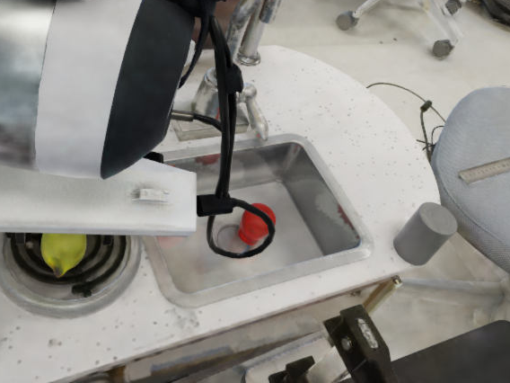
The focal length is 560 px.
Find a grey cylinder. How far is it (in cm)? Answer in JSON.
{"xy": [410, 244], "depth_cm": 60.1}
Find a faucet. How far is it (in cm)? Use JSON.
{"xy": [234, 30], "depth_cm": 58.6}
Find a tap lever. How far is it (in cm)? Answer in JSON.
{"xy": [247, 94], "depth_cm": 67.2}
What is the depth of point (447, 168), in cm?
90.9
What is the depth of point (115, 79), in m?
0.20
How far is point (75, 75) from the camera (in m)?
0.19
